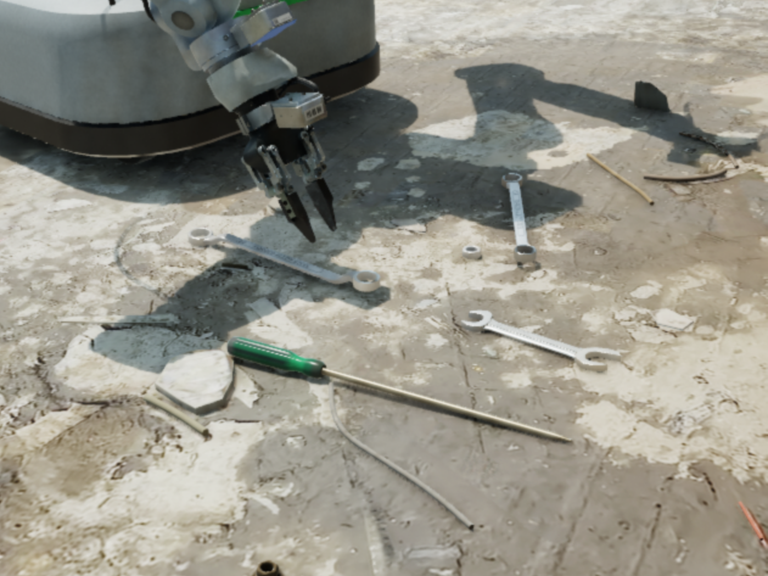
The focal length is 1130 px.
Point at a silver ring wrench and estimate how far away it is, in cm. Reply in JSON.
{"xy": [330, 277], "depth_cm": 128.6}
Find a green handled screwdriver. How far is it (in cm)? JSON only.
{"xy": [246, 353], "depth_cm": 112.8}
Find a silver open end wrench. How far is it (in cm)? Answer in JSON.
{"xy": [558, 347], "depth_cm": 111.3}
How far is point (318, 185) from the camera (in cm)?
126.5
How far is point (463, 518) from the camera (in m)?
0.890
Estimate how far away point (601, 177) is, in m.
1.519
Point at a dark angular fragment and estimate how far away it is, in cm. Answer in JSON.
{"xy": [650, 100], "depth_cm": 174.1}
